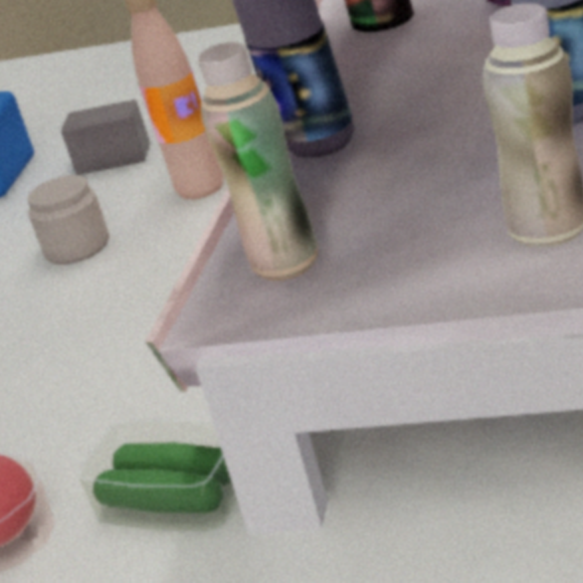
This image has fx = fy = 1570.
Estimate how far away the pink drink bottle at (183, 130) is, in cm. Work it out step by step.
Real span ≈ 20.9 cm
Endpoints: (143, 12), (205, 196)
Span in pixels = √((205 - 143)² + (196 - 12)²) = 194 px
Distance from the camera = focal length × real span / span in pixels = 1570 × 20.9 / 194 = 169.1 cm
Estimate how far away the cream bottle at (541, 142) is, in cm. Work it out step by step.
Real span ≈ 5.4 cm
Endpoints: (497, 149), (574, 137)
Span in pixels = √((574 - 497)² + (149 - 137)²) = 78 px
Distance from the camera = focal length × real span / span in pixels = 1570 × 5.4 / 78 = 108.7 cm
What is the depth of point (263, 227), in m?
1.131
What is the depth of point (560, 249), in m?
1.107
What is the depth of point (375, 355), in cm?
106.6
